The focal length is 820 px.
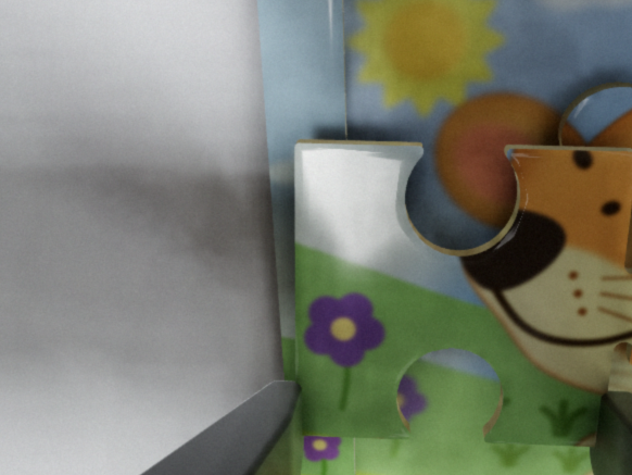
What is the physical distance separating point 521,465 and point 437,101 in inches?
2.53

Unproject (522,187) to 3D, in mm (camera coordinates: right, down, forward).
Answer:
(25, -6, 97)

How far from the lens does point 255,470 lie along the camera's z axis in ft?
0.268

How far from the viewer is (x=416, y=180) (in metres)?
0.112

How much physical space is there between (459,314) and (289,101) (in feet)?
0.115

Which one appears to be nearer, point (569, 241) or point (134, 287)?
point (569, 241)

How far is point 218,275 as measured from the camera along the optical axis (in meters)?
0.125

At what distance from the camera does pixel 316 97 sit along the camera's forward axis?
4.16 inches

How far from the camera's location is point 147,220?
0.122 m

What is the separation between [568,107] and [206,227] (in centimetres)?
5.4

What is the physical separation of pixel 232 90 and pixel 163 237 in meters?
0.026

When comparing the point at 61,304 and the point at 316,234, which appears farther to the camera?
the point at 61,304

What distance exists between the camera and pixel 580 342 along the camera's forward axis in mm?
103

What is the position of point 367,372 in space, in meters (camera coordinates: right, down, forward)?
(0.007, 0.017, 0.106)

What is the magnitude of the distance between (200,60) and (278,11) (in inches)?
0.58

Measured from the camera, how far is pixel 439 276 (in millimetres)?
101

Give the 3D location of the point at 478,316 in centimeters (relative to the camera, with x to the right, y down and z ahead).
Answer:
(2.0, 1.0, 10.3)

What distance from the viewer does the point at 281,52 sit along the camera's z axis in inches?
4.07

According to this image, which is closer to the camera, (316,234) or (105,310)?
(316,234)

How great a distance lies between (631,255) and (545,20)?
3.7 centimetres

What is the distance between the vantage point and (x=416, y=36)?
4.07 inches
